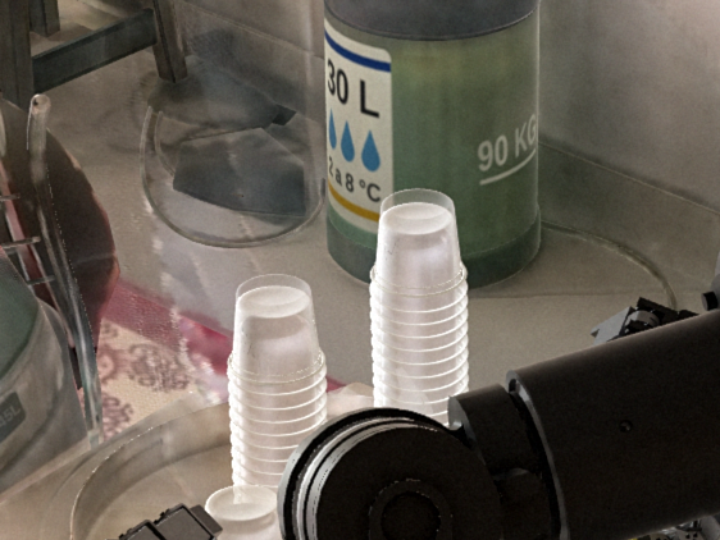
Prompt: Grasp planning: width of the plastic cup located at (263, 321), in m?
Response: 0.06 meters

Prompt: What's the length of the vector from the chair located at (94, 431) to the plastic cup located at (263, 321), in m?
Response: 0.50 meters

Prompt: how long is the plastic cup located at (263, 321)
[m]
Response: 0.09 meters

Prompt: What's the camera's distance to the plastic cup located at (263, 321), in m?
Response: 2.51 meters

